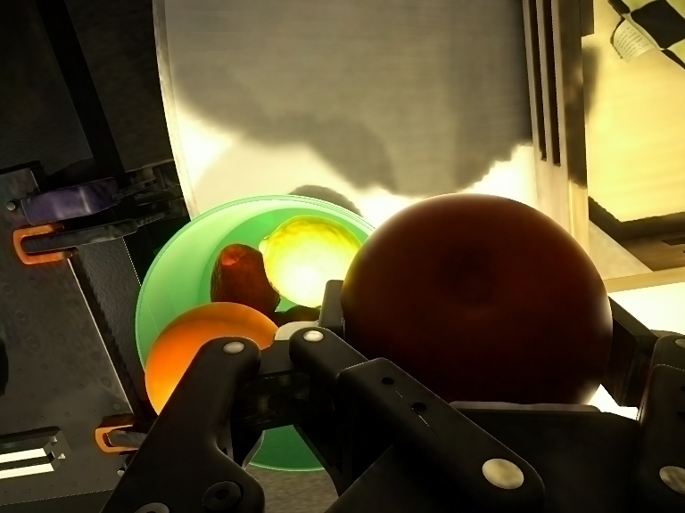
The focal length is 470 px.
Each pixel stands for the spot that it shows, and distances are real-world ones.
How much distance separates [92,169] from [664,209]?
39.9 centimetres

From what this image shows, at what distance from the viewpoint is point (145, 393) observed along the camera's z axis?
1.421 ft

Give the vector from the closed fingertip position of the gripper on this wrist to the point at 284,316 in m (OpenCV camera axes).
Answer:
(-0.073, 0.021, 0.109)

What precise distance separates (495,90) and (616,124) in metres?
0.070

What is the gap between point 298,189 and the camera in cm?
29.0

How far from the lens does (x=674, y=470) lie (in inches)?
2.68

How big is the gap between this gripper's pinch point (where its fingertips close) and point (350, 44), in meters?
0.166

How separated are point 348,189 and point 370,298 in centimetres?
17.6

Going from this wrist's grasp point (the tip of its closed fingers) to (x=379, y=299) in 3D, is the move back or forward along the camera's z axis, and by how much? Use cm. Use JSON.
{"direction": "back", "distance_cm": 5.1}

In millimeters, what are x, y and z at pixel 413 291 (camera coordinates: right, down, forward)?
(17, 9, 114)

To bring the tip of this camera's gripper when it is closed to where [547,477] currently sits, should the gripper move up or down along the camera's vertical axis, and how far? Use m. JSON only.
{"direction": "down", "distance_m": 0.021}

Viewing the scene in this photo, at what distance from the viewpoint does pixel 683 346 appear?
110mm

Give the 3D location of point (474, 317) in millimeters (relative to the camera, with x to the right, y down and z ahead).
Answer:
(31, 14, 109)

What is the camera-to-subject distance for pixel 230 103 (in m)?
0.276

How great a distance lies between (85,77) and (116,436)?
304 millimetres

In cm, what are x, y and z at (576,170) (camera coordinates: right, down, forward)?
(11.2, -4.1, 22.4)

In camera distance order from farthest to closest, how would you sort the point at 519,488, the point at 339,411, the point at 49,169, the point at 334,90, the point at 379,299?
the point at 49,169
the point at 334,90
the point at 379,299
the point at 339,411
the point at 519,488

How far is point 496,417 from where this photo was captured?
0.089m

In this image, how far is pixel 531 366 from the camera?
0.105m

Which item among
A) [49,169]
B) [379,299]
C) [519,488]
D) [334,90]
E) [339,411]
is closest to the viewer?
[519,488]

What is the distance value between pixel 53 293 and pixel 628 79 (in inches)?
17.22

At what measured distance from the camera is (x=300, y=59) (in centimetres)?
26.6

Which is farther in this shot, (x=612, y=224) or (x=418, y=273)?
(x=612, y=224)

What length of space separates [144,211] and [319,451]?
0.397m

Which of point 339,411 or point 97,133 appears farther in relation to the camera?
point 97,133

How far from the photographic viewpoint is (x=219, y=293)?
26.4cm

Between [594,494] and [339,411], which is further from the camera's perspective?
[339,411]
